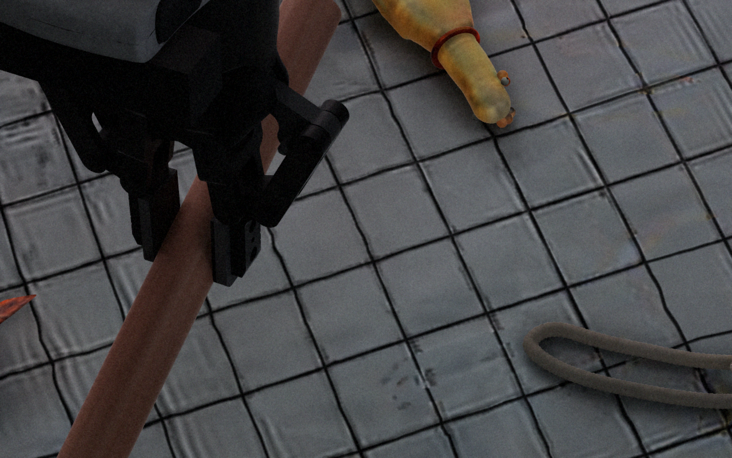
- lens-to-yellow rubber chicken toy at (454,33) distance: 130 centimetres
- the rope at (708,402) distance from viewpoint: 119 centimetres
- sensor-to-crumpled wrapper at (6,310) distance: 124 centimetres
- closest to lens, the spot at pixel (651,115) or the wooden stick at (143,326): The wooden stick at (143,326)
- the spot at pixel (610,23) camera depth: 133 centimetres
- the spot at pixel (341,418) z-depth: 121 centimetres
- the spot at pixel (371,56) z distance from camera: 133 centimetres
